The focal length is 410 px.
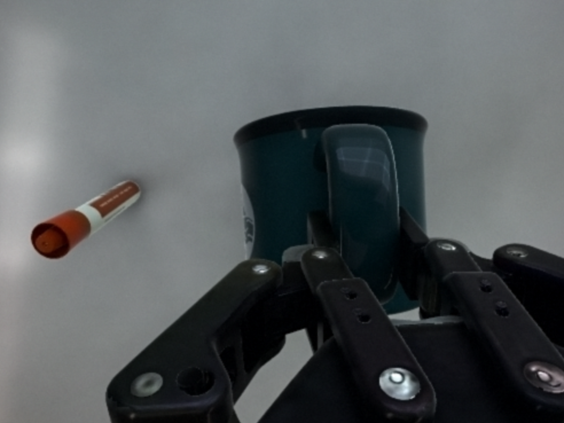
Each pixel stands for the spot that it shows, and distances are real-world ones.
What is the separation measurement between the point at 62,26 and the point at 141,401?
291 mm

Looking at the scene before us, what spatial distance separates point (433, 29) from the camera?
0.939ft

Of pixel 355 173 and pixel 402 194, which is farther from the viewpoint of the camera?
pixel 402 194

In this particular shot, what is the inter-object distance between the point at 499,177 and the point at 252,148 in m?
0.212

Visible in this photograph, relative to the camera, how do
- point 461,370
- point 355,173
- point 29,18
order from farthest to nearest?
point 29,18, point 355,173, point 461,370

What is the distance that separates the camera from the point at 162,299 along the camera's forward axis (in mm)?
340

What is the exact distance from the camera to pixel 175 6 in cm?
28.1

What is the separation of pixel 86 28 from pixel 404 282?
0.883 feet

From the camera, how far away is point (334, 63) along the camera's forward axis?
29.2 centimetres

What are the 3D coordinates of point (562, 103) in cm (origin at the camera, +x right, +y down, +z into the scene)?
(20.3, -7.8, 30.1)

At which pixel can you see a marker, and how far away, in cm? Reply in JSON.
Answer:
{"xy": [96, 208], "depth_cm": 24.5}

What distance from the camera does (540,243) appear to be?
330 millimetres

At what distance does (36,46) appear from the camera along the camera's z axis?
28.6cm

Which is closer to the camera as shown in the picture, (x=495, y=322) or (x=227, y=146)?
(x=495, y=322)

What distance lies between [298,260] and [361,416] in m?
0.066

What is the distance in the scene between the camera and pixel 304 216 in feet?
0.608

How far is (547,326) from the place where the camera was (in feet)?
0.396

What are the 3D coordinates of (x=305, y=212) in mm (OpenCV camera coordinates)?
(10, 1, 185)
